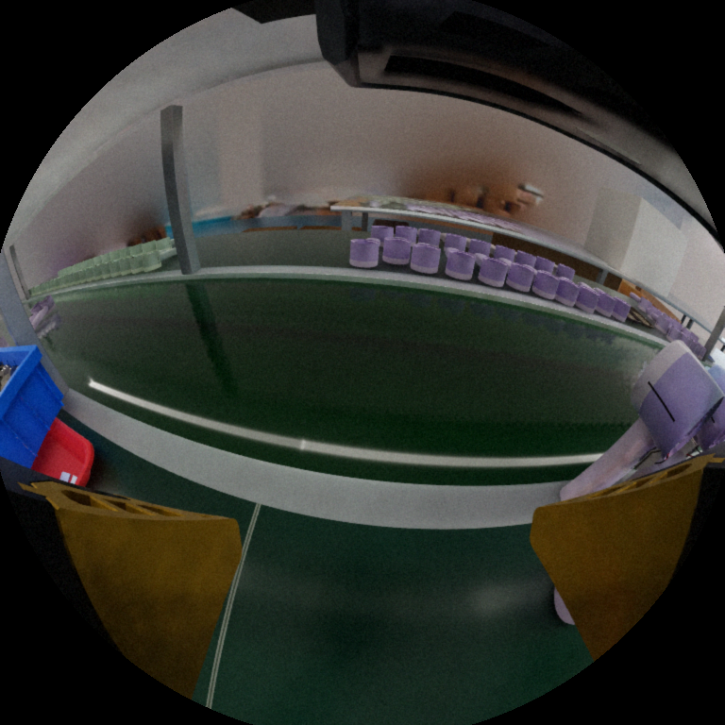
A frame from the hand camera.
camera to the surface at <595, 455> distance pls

Approx. 218 mm.

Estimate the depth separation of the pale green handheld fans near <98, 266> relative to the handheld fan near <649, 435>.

Approx. 492 mm.

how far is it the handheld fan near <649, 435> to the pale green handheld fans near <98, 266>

Approx. 1374 mm.

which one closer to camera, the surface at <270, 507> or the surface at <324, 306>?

The surface at <270, 507>.

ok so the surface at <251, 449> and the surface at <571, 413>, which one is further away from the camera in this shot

The surface at <571, 413>.

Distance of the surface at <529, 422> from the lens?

Approx. 263 mm.

